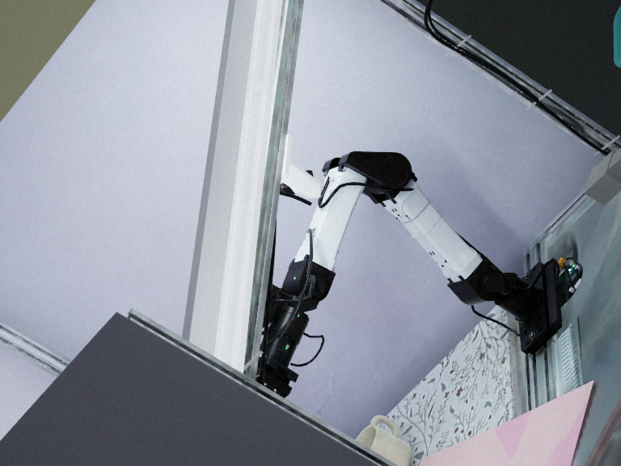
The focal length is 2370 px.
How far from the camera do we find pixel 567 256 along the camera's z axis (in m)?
4.201

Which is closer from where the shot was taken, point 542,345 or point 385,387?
point 542,345

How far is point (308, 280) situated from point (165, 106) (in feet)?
1.833

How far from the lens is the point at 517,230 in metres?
4.358

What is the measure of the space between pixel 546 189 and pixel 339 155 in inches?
15.01

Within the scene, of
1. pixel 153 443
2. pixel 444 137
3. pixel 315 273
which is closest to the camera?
pixel 153 443

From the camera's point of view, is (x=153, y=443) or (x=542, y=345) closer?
(x=153, y=443)

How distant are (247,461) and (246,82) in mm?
758

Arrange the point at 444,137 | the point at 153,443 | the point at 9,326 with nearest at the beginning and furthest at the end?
the point at 153,443, the point at 444,137, the point at 9,326

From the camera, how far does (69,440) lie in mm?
3042

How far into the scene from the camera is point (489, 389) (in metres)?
4.202

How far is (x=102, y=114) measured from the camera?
167.07 inches

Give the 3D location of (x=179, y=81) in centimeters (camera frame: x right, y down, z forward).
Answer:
(-23.1, -26.8, 419.7)

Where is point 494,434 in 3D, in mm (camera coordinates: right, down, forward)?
(316, 345, 4080)

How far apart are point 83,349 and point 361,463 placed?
0.389m

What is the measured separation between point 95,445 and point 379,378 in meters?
1.578

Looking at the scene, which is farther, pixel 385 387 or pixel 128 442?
pixel 385 387

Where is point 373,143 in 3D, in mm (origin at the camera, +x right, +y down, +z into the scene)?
(112, -160, 4258)

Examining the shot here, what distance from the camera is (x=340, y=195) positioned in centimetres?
400.8

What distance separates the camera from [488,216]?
434.2 cm

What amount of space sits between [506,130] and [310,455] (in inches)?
52.25

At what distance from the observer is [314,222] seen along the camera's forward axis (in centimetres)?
400.5

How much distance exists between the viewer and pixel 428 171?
4.289 meters
